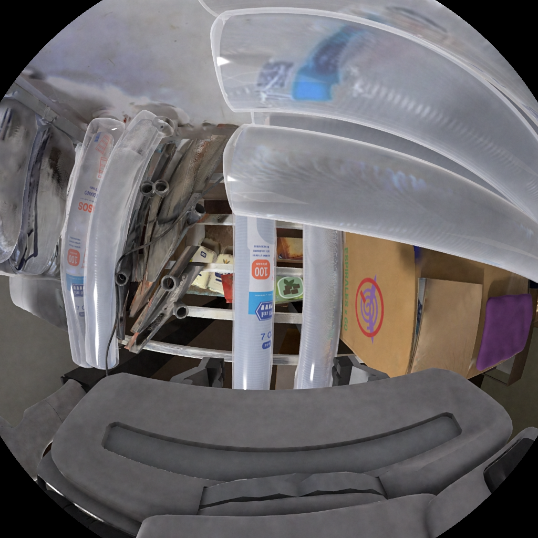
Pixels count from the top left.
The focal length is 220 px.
(1) Please tell me how far I should go up or down in the end effector's frame to center on the purple cloth at (502, 337). [centimetres] Just the number. Use signs: + is down.
Solution: 2.1
(2) What vertical offset, in the gripper frame, lies between the spot at pixel (455, 259) and the gripper's approach axis (centimetres)? Just the number. Use signs: + is down.
Solution: -7.7
(3) To center the gripper on the purple cloth at (502, 337), go left or right?
Solution: right
(4) If the hand keeps moving straight where it points, how far until the fingertips are level with the purple cloth at (502, 337) (centimetres)? Just the number.
Solution: 1.0
(5) My camera shows the spot at pixel (413, 324); should I move up or down in this frame to point straight at it?
Solution: up
